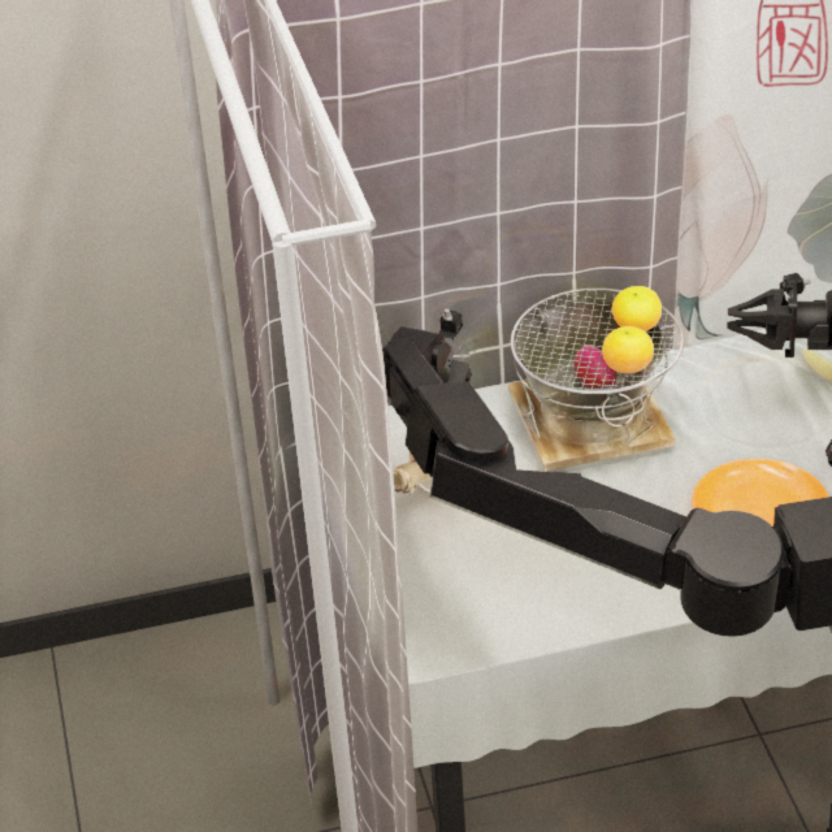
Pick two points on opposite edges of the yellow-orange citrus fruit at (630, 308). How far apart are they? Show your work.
Actual size ~ 7.4 cm
Edges: (612, 308), (661, 308)
Size in the image = 661 - 612 = 49 px
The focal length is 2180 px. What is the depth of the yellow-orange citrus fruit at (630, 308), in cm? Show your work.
Distance from the camera = focal length * actual size / size in the image = 2180 * 7.4 / 49 = 329.2 cm
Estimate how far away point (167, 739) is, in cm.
394.2
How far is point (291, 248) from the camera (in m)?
2.306
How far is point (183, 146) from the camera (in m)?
3.561
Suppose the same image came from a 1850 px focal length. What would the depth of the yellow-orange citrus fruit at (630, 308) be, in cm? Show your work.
Distance from the camera = focal length * actual size / size in the image = 1850 * 7.4 / 49 = 279.4 cm
